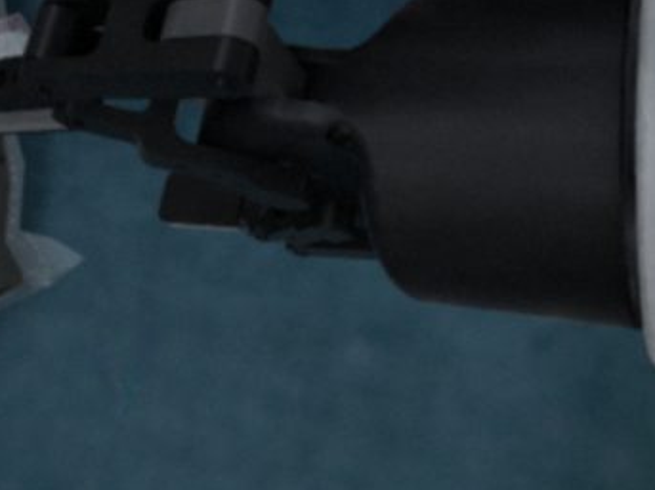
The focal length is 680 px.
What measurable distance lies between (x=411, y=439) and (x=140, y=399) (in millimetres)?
144

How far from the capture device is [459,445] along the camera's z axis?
402 millimetres

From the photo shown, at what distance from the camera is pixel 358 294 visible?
39.7cm

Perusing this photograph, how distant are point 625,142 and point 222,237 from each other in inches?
10.55

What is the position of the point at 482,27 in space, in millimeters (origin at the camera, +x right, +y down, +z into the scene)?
(27, -43, 141)

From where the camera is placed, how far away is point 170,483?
13.61 inches

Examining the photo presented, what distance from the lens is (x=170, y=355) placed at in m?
0.35

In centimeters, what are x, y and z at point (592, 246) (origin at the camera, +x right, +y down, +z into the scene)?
(4.2, -0.1, 13.5)

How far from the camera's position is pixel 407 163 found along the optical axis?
0.14 m

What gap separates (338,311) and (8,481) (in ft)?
0.63

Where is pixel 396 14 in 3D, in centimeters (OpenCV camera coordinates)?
(1.3, -5.1, 15.4)

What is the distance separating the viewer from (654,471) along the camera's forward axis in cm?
43.8

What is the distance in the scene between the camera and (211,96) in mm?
135

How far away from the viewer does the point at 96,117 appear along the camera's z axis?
15.8cm

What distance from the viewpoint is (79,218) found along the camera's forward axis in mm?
348

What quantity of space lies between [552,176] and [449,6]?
43mm
